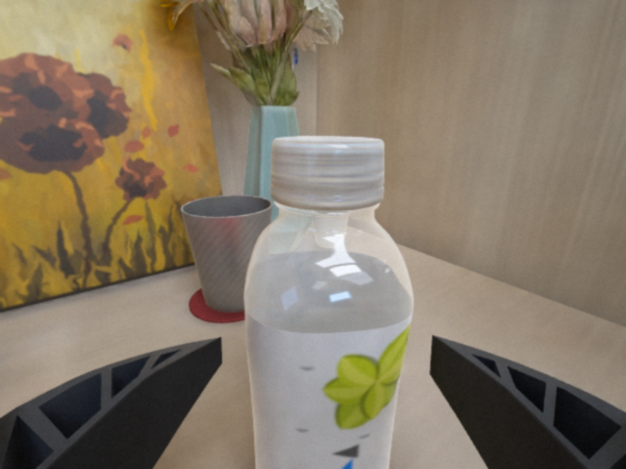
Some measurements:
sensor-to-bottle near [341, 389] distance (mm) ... 107
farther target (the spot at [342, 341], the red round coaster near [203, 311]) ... red round coaster near [203, 311]
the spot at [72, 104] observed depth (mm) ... 337
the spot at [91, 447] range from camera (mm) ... 64
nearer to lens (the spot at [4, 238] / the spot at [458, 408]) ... spot at [458, 408]
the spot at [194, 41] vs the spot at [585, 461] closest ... spot at [585, 461]
